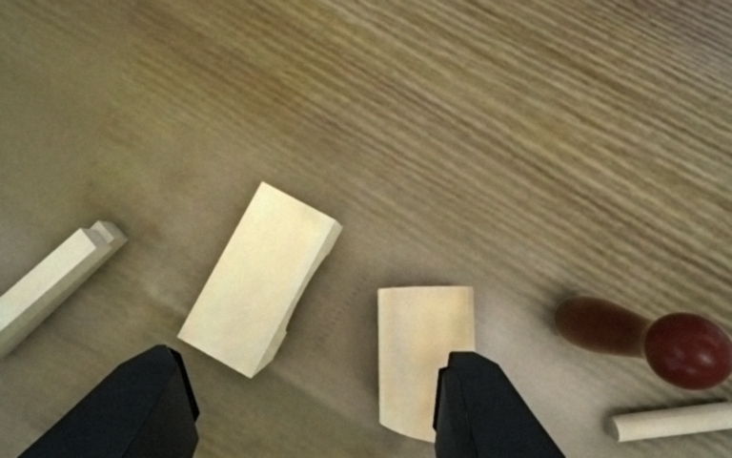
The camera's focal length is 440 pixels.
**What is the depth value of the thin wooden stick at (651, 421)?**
158 mm

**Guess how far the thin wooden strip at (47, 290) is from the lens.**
159 mm

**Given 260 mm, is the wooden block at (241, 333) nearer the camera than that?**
Yes

